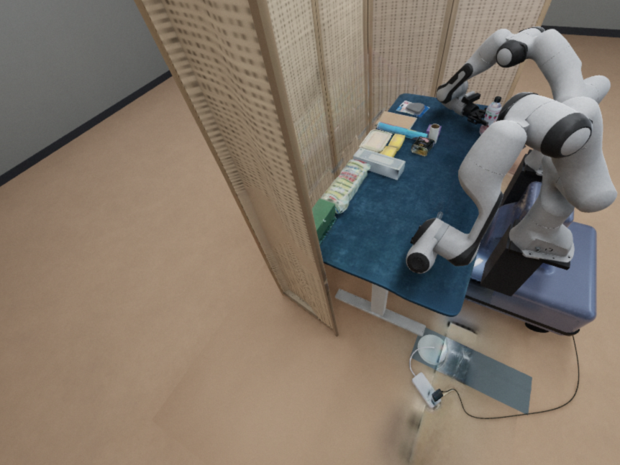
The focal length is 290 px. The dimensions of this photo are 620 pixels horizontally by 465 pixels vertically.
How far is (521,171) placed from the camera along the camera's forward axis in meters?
1.369

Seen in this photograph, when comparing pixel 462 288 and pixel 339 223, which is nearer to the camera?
pixel 462 288

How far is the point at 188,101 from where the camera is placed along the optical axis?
922 millimetres

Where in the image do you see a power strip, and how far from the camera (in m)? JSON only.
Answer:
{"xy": [430, 397], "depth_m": 1.468}

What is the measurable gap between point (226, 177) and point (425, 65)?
167.5 centimetres

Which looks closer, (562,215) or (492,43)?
(562,215)

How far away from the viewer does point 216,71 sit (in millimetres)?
774

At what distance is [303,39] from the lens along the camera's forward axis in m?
1.484

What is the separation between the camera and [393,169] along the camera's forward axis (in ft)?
4.647

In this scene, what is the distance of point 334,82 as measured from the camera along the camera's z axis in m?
1.822

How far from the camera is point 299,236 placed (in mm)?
1069

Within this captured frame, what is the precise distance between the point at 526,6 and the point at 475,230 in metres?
1.705

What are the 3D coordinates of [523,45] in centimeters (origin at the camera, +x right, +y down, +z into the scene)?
(85.9, -75.2, 112.1)

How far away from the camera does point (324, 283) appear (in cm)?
120.8

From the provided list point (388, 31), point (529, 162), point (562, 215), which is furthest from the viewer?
point (388, 31)

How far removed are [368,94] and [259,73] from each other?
6.039 feet

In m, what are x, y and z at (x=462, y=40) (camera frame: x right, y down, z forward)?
(0.976, -1.229, 1.807)

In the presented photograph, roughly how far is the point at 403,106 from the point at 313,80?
0.607 metres
